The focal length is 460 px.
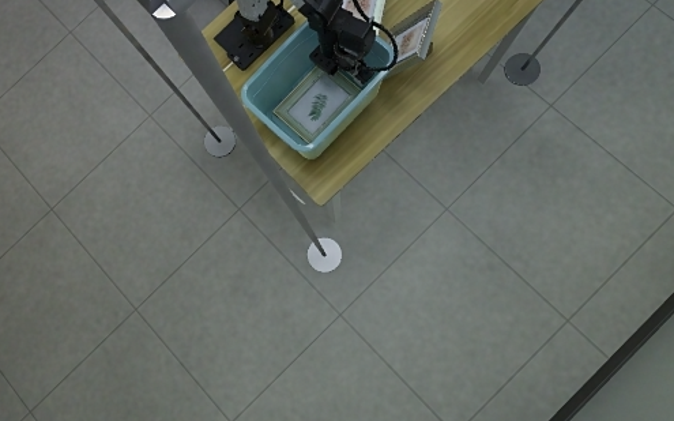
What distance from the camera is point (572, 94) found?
1978mm

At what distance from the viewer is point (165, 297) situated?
73.25 inches

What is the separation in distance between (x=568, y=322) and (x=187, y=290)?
1485 mm

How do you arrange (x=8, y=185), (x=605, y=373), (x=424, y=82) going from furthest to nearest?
(x=8, y=185) > (x=605, y=373) > (x=424, y=82)

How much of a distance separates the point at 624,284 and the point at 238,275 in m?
1.47

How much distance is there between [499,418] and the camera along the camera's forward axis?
5.846 ft

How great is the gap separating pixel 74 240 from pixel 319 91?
1.38m

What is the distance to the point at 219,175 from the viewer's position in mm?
1942

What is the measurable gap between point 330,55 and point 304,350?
120.0cm

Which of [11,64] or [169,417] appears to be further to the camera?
[11,64]

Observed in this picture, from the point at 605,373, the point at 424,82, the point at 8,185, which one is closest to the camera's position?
the point at 424,82

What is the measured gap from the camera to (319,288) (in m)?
1.86

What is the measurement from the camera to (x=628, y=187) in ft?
6.28

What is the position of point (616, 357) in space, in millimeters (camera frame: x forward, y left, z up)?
(1783, -992, -530)

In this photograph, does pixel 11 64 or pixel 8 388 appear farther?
pixel 11 64

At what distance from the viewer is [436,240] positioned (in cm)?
188.9

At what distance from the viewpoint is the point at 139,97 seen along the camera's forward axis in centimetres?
200.4

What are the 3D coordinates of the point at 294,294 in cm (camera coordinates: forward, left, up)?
(185.9, 17.8, -34.1)

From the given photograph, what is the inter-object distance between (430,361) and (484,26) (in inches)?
47.30

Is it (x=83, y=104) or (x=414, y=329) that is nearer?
(x=414, y=329)

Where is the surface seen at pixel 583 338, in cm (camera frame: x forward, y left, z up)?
(182.6, -90.3, -47.6)

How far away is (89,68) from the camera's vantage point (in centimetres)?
203.0

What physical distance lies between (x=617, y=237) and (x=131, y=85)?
2.11 metres
